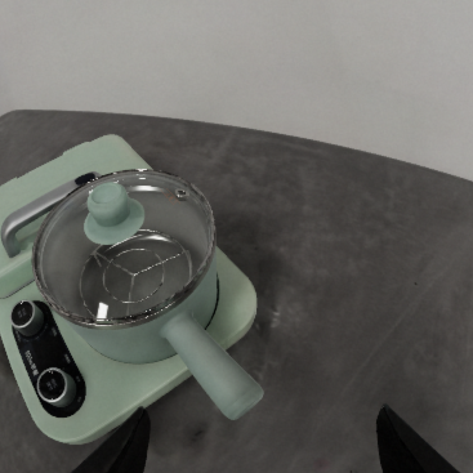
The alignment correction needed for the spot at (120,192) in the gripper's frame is 10 cm left and 5 cm up.
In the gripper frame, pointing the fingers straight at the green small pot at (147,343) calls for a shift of 9 cm left and 6 cm down.
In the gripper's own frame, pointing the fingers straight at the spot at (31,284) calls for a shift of 25 cm left and 6 cm down.
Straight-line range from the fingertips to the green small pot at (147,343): 16 cm.
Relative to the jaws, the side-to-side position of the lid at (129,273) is 9 cm left.
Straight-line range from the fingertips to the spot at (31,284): 33 cm.
